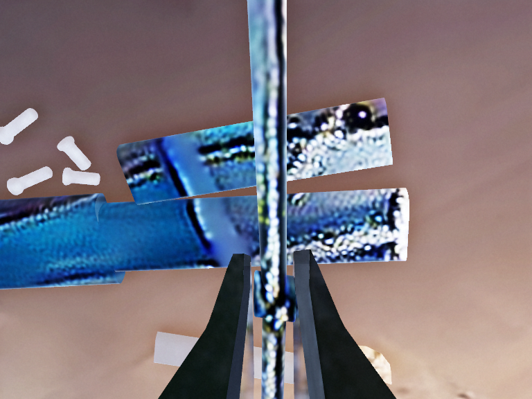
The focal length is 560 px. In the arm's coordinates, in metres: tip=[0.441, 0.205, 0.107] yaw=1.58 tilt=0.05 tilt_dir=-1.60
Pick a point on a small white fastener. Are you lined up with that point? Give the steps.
Small white fastener: at (69, 141)
Spot straight below the gripper: (276, 261)
Offset right in the image ≈ -0.056 m
Offset up in the image ≈ 0.035 m
Image right, in the arm's axes = (cos(yaw), sin(yaw)) = (cos(1.58), sin(1.58)) = (-0.009, 1.000)
Image up, in the arm's axes = (-sin(yaw), cos(yaw)) = (-1.000, -0.009)
Move = offset right × image right + offset up × image up = -0.056 × (-0.009, 1.000) + 0.035 × (-1.000, -0.009) = (-0.034, -0.056) m
New position = tip + move = (0.441, 0.205) + (-0.034, -0.056) = (0.407, 0.149) m
Distance to move = √((-0.034)² + (-0.056)²) = 0.066 m
Lined up (within 0.02 m)? 0.066 ≥ 0.02, so no
